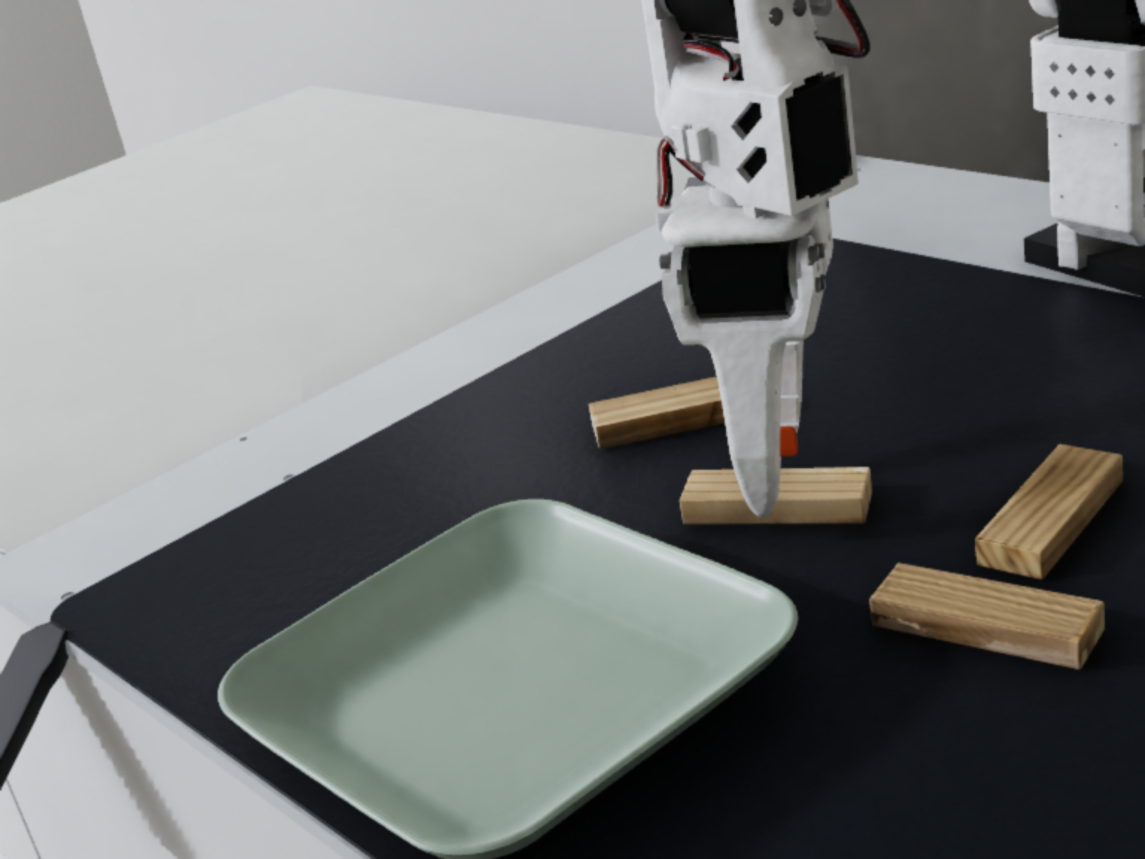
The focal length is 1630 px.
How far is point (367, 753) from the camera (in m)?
0.475
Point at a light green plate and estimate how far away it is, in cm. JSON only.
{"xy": [507, 661], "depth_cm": 50.6}
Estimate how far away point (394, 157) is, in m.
1.057
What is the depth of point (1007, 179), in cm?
81.3
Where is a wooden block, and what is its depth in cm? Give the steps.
Pixel: (1065, 482)
Edge pixels: (1021, 486), (1079, 534)
Apparent size = √((1079 − 1021)² + (534 − 486)²) = 75 px
Real size ≈ 2.5 cm
Depth = focal length × real size / apparent size = 1630 × 2.5 / 75 = 54.3 cm
